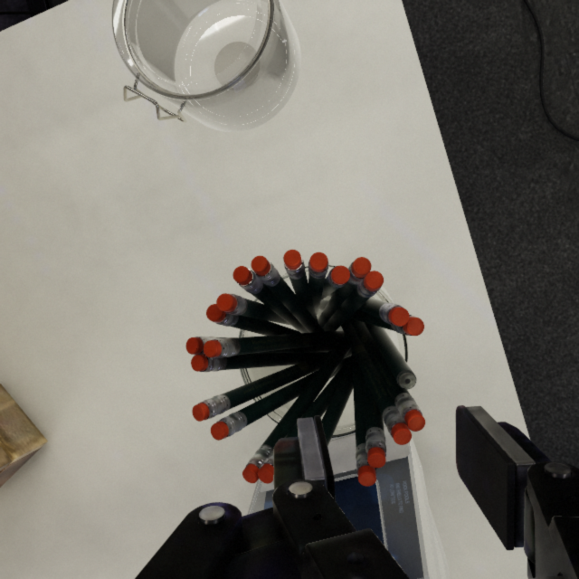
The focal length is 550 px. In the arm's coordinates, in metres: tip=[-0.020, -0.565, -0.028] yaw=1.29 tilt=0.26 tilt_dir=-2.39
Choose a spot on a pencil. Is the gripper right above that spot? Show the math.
Pencil: pixel (397, 359)
Where the gripper would land: (391, 389)
Gap right in the image ≈ 0.003 m
Gap up in the image ≈ 0.012 m
Image right, in the arm's axes = (cos(yaw), sin(yaw)) = (cos(1.29), sin(1.29)) = (0.277, 0.961)
Image up, in the arm's axes = (-sin(yaw), cos(yaw)) = (-0.961, 0.277)
Move = gap right × image right + gap up × image up = 0.003 × (0.277, 0.961) + 0.012 × (-0.961, 0.277) = (-0.011, 0.006) m
Target = tip + move = (-0.020, -0.565) + (-0.011, 0.006) = (-0.031, -0.559) m
Distance to move = √((-0.011)² + 0.006²) = 0.013 m
Lined up (within 0.02 m)? 0.013 < 0.02, so yes
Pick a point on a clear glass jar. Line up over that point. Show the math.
Clear glass jar: pixel (189, 47)
Where the gripper would land: (391, 389)
Gap right in the image ≈ -0.132 m
Gap up in the image ≈ 0.215 m
Image right, in the arm's axes = (cos(yaw), sin(yaw)) = (cos(1.29), sin(1.29)) = (0.277, 0.961)
Image up, in the arm's axes = (-sin(yaw), cos(yaw)) = (-0.961, 0.277)
Move = gap right × image right + gap up × image up = -0.132 × (0.277, 0.961) + 0.215 × (-0.961, 0.277) = (-0.243, -0.067) m
Target = tip + move = (-0.020, -0.565) + (-0.243, -0.067) = (-0.263, -0.632) m
Distance to move = √((-0.243)² + (-0.067)²) = 0.252 m
Lined up already (within 0.02 m)? 0.252 ≥ 0.02, so no
